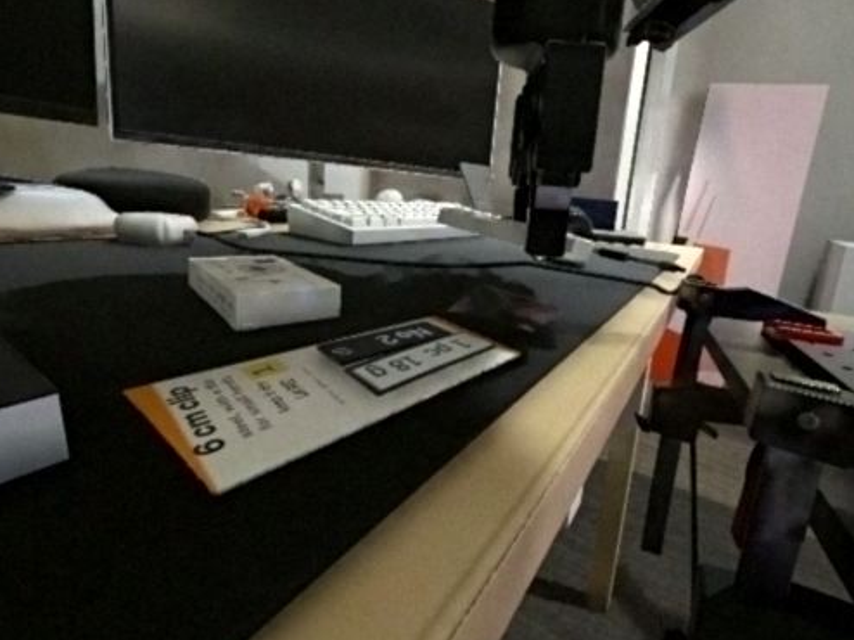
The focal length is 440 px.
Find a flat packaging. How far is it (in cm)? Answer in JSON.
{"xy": [249, 417], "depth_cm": 11.9}
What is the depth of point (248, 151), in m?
0.684
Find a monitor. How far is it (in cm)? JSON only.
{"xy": [303, 9], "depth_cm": 70.4}
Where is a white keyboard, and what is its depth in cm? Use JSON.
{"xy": [420, 220], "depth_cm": 54.0}
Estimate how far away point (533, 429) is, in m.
0.136
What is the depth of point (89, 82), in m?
0.533
